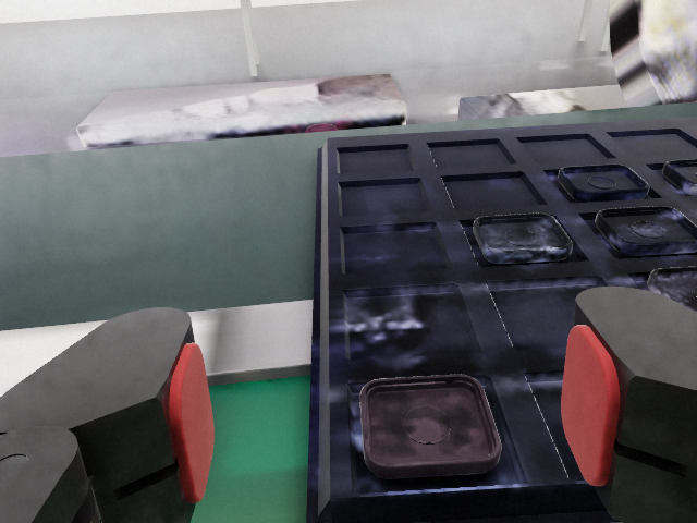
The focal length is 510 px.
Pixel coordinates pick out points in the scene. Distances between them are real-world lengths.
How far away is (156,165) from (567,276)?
0.34m

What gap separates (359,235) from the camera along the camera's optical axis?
30.7cm

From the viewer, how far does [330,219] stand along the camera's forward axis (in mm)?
316

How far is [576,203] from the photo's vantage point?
31.9 centimetres

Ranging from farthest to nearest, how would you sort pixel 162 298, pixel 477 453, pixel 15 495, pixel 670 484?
1. pixel 162 298
2. pixel 477 453
3. pixel 670 484
4. pixel 15 495

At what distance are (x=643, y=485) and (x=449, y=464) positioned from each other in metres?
0.07

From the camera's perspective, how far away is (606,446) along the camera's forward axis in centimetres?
11.2

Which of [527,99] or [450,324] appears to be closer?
[450,324]

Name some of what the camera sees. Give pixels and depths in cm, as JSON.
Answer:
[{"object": "watch housing", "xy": [588, 190], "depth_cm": 33.0}]

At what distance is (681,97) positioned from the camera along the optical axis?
0.55 metres

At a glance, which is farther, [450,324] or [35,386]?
[450,324]

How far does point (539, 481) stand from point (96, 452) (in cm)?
13.8

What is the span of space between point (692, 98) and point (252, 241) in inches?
20.49

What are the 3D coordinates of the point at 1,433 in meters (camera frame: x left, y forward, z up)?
(0.065, 0.095, -0.032)

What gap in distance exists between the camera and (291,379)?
24.0 centimetres

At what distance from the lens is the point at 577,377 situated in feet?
0.42

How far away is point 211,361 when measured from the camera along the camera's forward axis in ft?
0.79

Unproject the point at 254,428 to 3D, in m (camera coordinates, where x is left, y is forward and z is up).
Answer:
(0.041, 0.218, -0.072)
